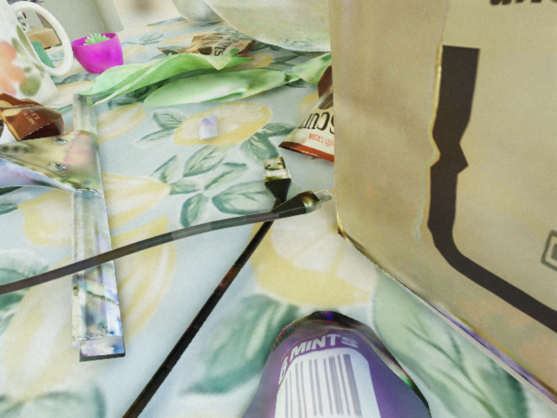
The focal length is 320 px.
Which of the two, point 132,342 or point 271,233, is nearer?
point 132,342

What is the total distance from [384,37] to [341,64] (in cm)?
2.1

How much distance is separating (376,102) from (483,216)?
0.042 metres

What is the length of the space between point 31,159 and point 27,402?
13.9 cm

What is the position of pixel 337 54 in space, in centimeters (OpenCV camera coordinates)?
(1.8, -4.8, 10.0)

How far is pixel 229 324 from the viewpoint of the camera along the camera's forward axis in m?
0.123

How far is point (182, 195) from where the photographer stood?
18.9 cm

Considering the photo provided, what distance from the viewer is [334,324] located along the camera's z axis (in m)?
0.112

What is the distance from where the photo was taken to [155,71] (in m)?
0.290

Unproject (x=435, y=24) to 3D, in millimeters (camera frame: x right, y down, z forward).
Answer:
(33, -39, 68)

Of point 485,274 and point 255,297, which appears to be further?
point 255,297

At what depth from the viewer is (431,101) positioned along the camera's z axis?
0.077 metres

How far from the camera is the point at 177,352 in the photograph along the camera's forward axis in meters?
0.107

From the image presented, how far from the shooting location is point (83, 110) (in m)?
0.286

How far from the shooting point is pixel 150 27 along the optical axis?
1.917 feet

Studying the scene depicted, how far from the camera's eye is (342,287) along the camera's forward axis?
0.425 feet

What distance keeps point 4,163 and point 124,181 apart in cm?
6.3

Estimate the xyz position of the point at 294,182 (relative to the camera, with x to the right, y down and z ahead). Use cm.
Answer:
(0.9, -1.6, 18.6)

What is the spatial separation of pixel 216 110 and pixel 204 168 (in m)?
0.090

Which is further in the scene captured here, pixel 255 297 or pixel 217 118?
pixel 217 118

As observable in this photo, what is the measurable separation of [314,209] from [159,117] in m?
0.199

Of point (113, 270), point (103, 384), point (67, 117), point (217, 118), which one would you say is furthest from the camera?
point (67, 117)

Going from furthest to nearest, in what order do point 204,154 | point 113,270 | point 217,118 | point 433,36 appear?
1. point 217,118
2. point 204,154
3. point 113,270
4. point 433,36
